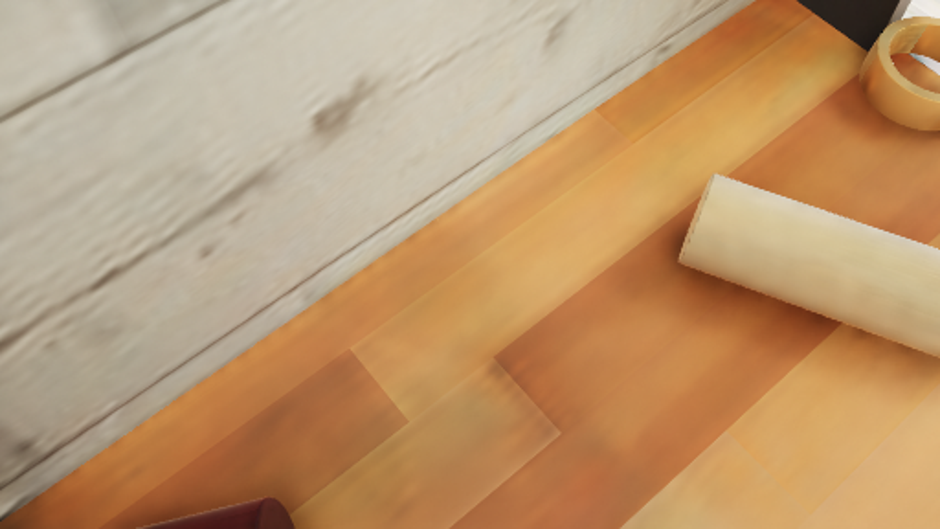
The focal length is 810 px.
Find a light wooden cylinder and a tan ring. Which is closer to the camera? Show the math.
Light wooden cylinder: pixel (720, 241), depth ≈ 23.3 cm
Tan ring: pixel (889, 90), depth ≈ 27.9 cm
Compare the depths: 23.3 < 27.9
Closer to the camera: light wooden cylinder
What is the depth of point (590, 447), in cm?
22.9
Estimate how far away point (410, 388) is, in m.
0.24
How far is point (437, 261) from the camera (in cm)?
25.8
